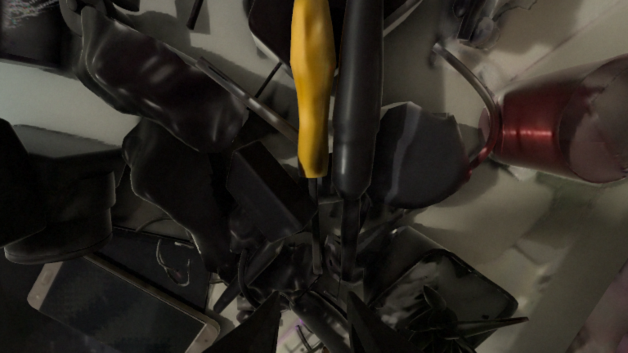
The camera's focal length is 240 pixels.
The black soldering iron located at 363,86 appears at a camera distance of twelve centimetres.
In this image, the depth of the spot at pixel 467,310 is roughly fifteen centimetres.
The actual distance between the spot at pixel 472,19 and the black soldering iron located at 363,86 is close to ten centimetres.
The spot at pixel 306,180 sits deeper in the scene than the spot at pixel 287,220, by three centimetres.
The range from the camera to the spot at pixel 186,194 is fifteen centimetres.
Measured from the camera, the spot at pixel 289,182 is fourteen centimetres away.
